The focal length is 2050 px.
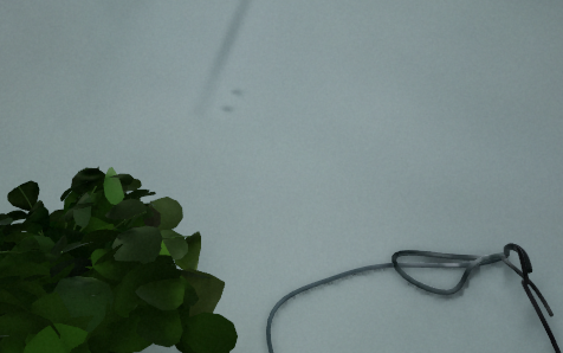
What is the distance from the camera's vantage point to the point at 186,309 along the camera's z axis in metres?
2.251

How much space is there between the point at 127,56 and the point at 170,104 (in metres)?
0.108

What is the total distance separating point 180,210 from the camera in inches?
94.47

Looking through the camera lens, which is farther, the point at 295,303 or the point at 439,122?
the point at 439,122

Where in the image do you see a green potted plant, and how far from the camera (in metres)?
(79,280), 2.220 metres

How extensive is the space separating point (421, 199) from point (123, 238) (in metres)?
0.564

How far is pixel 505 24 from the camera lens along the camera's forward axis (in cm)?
290.1

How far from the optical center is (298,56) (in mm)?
2838

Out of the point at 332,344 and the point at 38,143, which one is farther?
the point at 38,143

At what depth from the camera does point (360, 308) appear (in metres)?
2.559

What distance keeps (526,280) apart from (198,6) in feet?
2.211

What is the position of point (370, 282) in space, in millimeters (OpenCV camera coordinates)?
(113, 133, 2587)

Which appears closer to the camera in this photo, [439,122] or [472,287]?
[472,287]

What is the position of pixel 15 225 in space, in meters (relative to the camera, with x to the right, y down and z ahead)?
(-0.301, 0.056, 2.313)

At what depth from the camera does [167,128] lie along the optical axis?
2738 mm

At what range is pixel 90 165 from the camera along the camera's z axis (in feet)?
8.820

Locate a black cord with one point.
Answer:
[398,267]

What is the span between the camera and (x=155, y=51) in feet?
9.283

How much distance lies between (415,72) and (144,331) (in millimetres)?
785
